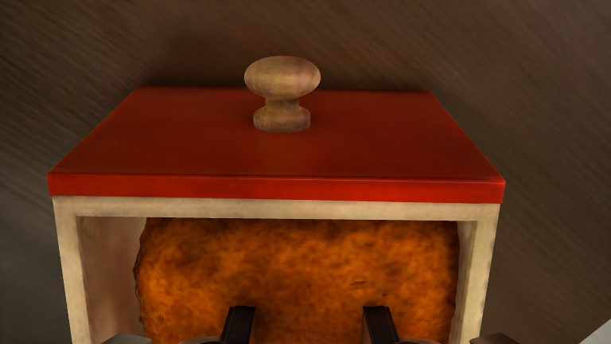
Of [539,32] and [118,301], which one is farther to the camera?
[539,32]

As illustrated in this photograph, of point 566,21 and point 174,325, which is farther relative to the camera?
point 566,21

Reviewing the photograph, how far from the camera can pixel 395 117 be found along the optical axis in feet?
0.63

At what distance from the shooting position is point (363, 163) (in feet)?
0.50

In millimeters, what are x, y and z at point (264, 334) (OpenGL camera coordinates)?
(-12, -46, -165)

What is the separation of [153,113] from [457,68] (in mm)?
116

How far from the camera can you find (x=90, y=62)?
223mm

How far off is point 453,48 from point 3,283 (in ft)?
0.73

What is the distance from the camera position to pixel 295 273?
0.16 meters

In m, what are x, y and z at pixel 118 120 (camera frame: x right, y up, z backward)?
(-0.059, 0.016, -0.184)

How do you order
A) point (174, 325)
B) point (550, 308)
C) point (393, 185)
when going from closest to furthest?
point (393, 185)
point (174, 325)
point (550, 308)

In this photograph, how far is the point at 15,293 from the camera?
26.8cm

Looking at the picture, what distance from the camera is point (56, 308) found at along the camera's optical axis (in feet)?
0.89

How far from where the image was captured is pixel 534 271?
267mm

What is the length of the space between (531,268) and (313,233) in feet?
0.49

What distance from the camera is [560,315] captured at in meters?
0.28

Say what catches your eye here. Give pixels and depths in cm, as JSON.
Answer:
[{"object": "wooden box", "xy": [370, 173], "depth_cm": 14.7}]

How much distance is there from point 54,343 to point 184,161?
17.8 cm
